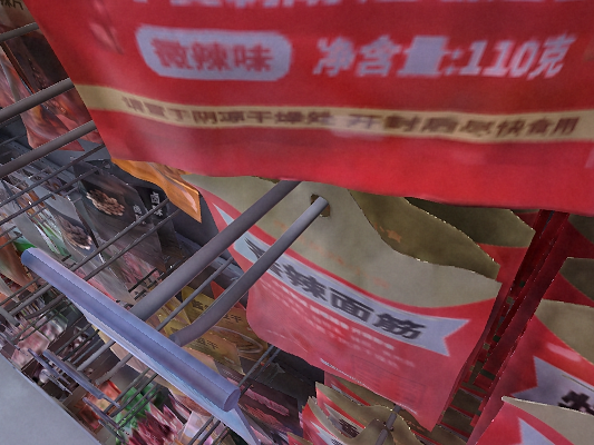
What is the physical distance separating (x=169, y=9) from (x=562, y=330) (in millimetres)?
204

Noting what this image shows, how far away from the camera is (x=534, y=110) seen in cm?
11.4

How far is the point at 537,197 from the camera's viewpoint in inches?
5.12

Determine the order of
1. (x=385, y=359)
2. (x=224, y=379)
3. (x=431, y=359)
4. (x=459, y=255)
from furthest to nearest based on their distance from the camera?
1. (x=385, y=359)
2. (x=431, y=359)
3. (x=459, y=255)
4. (x=224, y=379)

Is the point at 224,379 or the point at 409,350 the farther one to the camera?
the point at 409,350

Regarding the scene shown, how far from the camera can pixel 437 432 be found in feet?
1.478

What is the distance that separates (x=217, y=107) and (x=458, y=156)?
0.066 metres

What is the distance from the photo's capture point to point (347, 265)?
245 mm

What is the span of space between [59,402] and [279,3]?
5.618 feet

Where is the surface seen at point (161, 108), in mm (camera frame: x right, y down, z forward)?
(-38, -32, 130)

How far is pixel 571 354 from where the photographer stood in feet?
0.695

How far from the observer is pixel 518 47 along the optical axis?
100 mm

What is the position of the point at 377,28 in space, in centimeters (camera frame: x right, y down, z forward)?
(1.7, -4.1, 9.9)

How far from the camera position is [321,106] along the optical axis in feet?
0.390

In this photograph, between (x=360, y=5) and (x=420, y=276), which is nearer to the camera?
(x=360, y=5)

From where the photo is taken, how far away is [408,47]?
4.01 inches

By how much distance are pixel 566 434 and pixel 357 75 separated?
0.171m

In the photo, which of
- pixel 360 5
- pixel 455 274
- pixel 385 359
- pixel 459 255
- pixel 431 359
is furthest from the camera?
pixel 385 359

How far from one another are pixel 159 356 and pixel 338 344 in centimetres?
22.1

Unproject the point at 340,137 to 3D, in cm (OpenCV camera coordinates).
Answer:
(1.2, -2.4, 13.0)

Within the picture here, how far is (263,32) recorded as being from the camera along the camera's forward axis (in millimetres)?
101

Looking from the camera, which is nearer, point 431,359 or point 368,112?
point 368,112

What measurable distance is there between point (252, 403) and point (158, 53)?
0.823 m
